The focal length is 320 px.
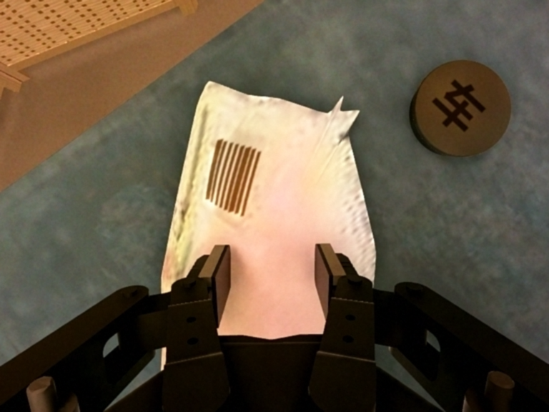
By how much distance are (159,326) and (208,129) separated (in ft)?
0.332

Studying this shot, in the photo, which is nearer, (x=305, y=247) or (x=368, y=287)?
(x=368, y=287)

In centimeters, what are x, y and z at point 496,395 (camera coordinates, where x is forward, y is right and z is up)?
(7.0, 4.8, -4.1)

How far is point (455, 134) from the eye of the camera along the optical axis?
0.576 ft

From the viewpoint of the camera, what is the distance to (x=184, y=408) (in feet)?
0.181

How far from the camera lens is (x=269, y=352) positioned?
81mm

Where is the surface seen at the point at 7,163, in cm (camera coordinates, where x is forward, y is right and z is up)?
(92.5, -76.3, 12.2)

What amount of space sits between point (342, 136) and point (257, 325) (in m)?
0.107

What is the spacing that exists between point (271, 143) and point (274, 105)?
23 millimetres

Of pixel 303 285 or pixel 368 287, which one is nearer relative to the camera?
pixel 368 287

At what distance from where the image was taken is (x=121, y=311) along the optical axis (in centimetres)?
9.8

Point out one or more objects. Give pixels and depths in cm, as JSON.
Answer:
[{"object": "dark round disc", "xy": [470, 111], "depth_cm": 17.6}]

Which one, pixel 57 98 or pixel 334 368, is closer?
pixel 334 368

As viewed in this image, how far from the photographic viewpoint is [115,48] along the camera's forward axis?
0.931m

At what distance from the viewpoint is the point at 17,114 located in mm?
927

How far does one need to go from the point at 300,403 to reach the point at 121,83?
1048 millimetres

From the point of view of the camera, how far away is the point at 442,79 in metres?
0.176

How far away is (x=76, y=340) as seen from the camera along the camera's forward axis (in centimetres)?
8.5
